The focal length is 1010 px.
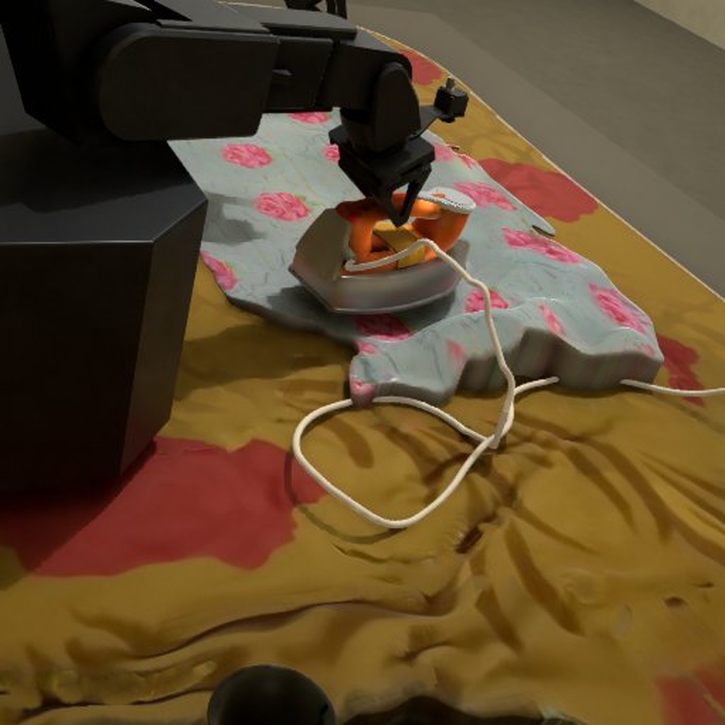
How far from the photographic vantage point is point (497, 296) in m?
1.21

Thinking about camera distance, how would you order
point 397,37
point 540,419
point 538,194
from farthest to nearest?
point 397,37 → point 538,194 → point 540,419

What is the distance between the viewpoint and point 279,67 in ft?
2.71

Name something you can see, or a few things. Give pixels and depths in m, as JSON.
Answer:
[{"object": "white power cord", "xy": [507, 407], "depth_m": 0.917}]

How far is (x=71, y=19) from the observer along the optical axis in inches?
25.08

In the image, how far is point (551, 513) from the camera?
915 mm

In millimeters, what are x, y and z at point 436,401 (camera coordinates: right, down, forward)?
(74, 39, 1007)

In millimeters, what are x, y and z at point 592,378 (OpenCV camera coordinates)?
(252, 18, 1103)

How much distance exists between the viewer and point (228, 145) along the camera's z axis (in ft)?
4.63

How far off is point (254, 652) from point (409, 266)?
52.9 centimetres

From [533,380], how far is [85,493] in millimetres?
515

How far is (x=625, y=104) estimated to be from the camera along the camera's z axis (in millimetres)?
2132

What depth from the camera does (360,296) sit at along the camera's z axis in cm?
104.8

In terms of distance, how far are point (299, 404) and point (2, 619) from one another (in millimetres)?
367

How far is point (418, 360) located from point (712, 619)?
36.6 centimetres

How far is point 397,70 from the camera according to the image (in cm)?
91.6

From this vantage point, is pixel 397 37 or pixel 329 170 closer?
pixel 329 170

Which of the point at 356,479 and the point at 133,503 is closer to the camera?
the point at 133,503
